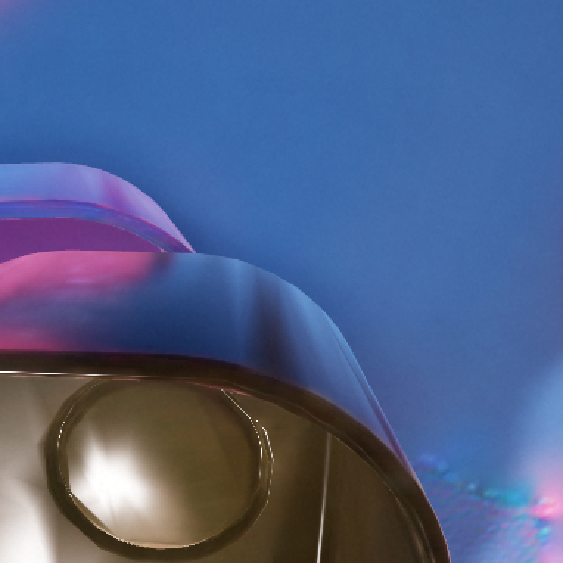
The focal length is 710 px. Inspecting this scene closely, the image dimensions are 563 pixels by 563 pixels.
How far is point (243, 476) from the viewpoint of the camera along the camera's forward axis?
0.06 m

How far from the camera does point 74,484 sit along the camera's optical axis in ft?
0.19

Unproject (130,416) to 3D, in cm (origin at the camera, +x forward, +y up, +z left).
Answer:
(5.7, -1.1, 1.3)

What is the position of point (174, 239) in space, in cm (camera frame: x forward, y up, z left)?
(5.4, 0.3, 0.8)

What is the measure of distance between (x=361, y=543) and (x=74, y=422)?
0.03m

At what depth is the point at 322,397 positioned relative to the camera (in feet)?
0.10

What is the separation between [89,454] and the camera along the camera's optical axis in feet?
0.19

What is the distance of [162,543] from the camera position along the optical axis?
61 mm

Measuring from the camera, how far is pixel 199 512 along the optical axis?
6.0cm

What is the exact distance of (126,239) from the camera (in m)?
0.08

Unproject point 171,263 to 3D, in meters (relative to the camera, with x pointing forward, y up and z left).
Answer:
(0.049, 0.001, 0.008)

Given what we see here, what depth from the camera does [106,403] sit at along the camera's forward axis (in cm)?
5.7

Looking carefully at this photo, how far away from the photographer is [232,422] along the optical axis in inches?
2.27
